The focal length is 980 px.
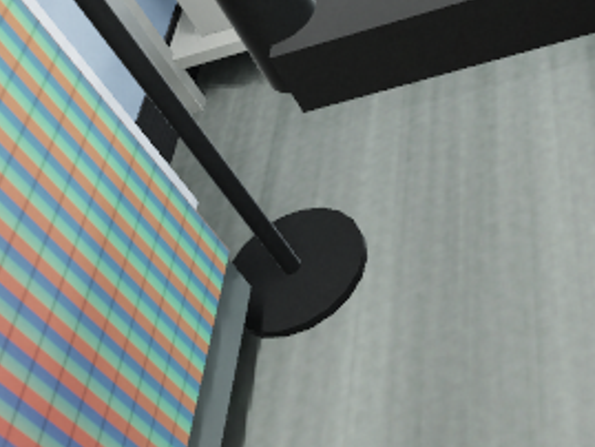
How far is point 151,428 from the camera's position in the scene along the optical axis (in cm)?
104.2

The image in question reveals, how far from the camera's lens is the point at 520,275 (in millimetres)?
1224

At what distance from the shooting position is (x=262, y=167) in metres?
1.616

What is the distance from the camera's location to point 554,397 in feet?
3.572

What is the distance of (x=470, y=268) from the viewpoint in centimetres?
127.1

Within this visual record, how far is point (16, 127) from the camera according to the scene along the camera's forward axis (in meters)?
0.963

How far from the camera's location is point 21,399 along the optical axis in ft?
2.914
